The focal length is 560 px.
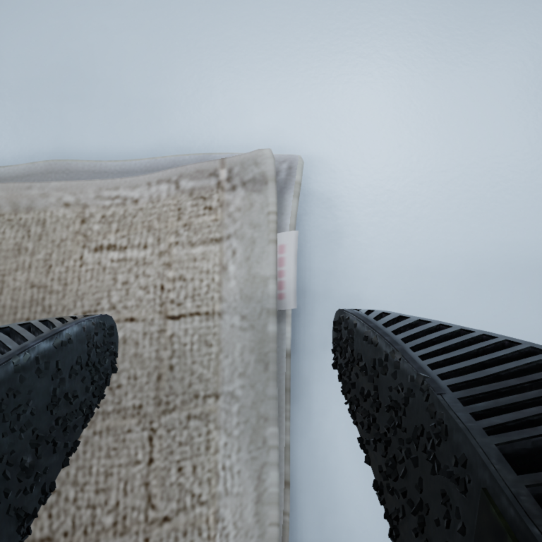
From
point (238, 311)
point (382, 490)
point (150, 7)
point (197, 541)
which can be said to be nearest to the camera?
point (382, 490)

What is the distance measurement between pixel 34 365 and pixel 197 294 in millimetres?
92

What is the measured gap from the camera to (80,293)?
0.175m

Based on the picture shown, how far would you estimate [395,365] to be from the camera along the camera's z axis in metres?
0.074

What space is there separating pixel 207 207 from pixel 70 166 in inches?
2.24

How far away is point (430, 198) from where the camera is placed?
201 millimetres

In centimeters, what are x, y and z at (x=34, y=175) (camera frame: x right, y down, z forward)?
(-8.3, -3.4, 19.8)

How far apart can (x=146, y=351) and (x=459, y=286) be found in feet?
0.339

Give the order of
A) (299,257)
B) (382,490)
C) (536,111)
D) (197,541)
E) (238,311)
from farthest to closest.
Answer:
(536,111) > (299,257) > (238,311) > (197,541) > (382,490)

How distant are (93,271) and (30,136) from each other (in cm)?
7.0

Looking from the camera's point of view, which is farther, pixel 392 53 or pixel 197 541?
pixel 392 53

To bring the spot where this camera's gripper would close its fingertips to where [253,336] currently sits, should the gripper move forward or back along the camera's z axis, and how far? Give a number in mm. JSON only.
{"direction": "forward", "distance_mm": 53}

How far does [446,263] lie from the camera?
19.1 centimetres

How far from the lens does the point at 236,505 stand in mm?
146

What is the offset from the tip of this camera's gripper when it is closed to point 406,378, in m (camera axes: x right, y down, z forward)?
(0.026, 0.001, -0.040)

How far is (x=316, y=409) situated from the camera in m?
0.171

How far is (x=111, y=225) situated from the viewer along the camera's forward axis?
0.601 ft

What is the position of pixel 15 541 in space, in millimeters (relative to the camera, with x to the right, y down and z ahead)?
(-34, 36, 74)

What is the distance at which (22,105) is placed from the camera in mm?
217

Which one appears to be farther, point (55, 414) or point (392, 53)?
point (392, 53)

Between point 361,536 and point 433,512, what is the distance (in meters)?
0.107

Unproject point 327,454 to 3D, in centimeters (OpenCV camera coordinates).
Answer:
(1.7, 5.4, 16.6)

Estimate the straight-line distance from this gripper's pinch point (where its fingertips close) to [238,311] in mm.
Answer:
56

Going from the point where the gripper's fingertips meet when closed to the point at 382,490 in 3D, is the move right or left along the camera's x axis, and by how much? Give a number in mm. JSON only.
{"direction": "right", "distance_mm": 24}

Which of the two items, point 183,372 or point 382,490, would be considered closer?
point 382,490

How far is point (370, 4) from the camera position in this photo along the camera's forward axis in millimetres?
238

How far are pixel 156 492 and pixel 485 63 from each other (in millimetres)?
199
